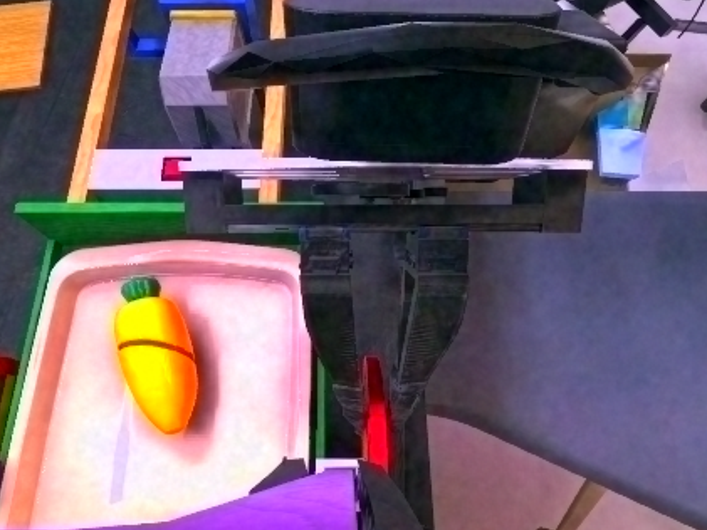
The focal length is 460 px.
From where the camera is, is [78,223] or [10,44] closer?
[78,223]

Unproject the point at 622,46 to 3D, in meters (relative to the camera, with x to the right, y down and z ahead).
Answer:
(0.048, -0.038, 0.089)

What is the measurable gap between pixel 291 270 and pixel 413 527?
177 mm

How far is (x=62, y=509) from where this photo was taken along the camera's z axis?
0.21m

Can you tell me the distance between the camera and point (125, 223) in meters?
0.26

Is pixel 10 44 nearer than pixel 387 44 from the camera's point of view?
No

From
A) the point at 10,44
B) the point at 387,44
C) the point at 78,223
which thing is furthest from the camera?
the point at 10,44

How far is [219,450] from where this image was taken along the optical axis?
226 millimetres

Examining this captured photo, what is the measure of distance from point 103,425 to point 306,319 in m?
0.15

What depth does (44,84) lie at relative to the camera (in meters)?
0.50

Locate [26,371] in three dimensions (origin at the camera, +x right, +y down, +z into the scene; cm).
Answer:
(-17.8, 6.1, 23.8)

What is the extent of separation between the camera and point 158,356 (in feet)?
0.71

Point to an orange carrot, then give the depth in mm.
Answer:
(167, 324), 225 mm

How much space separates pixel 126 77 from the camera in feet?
1.67

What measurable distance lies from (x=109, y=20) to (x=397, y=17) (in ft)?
0.99

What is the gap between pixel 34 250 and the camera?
39.7 cm

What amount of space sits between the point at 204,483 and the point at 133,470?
38 mm

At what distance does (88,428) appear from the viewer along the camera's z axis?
0.23 meters
